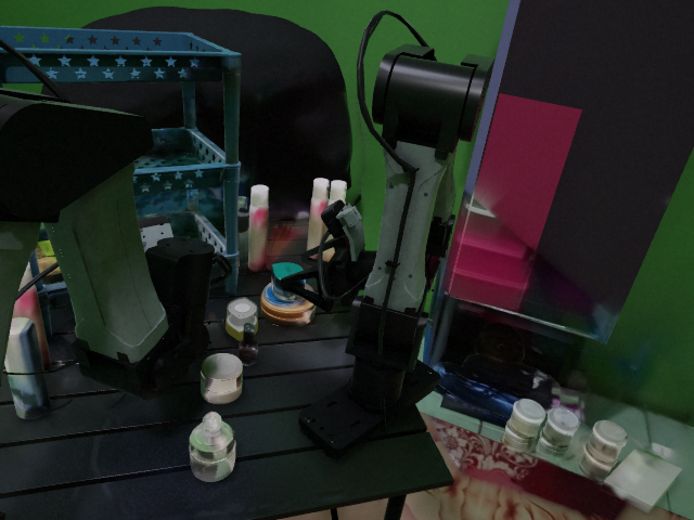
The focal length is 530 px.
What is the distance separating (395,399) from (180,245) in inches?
12.12

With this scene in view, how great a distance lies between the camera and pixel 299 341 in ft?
2.534

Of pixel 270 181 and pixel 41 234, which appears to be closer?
pixel 41 234

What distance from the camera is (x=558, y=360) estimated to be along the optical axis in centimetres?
145.7

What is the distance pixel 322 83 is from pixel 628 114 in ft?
1.941

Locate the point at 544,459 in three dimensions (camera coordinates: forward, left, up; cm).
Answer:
(129.0, -48.5, -49.0)

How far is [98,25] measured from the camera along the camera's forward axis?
3.100 feet

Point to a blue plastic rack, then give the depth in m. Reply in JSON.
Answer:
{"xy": [229, 177], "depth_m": 0.738}

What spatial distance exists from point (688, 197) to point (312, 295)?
3.329 feet

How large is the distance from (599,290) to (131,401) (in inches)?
37.65

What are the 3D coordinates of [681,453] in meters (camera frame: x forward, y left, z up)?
(1.376, -0.874, -0.506)

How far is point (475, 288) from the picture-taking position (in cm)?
126.2

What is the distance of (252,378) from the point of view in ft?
2.283

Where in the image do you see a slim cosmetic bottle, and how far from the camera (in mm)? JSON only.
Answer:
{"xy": [260, 219], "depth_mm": 877}

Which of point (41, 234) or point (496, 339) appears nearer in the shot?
point (41, 234)

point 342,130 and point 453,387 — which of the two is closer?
point 342,130

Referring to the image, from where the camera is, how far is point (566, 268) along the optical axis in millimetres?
1150

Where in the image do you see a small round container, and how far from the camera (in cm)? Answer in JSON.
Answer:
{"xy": [211, 458], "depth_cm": 52.6}

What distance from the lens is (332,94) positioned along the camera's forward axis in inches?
43.95

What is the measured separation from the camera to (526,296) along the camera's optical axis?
1215 mm
